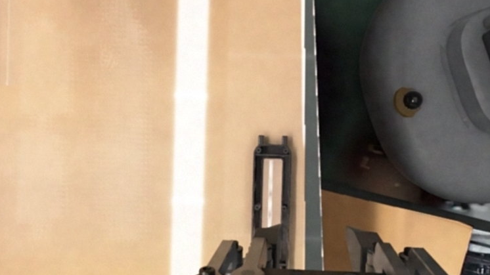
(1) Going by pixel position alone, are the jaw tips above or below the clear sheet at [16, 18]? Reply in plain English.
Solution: The jaw tips appear below the clear sheet at [16, 18] in the shot.
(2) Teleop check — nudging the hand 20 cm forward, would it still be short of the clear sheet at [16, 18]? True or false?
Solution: false
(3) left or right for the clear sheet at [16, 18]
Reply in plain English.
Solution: The clear sheet at [16, 18] lies to the gripper's left.
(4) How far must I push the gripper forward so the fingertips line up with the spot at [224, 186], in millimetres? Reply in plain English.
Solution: In the pointing direction, the distance still to close between the jaws and the spot at [224, 186] is 83 mm.
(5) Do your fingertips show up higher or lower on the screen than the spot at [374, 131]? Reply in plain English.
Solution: In the image, the fingertips appear lower than the spot at [374, 131].
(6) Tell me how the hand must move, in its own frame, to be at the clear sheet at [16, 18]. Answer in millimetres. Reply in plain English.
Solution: The hand-frame displacement from the fingertips to the clear sheet at [16, 18] is 265 mm to the left, 159 mm up and 94 mm forward.
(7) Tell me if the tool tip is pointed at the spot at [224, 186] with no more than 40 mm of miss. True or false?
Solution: false
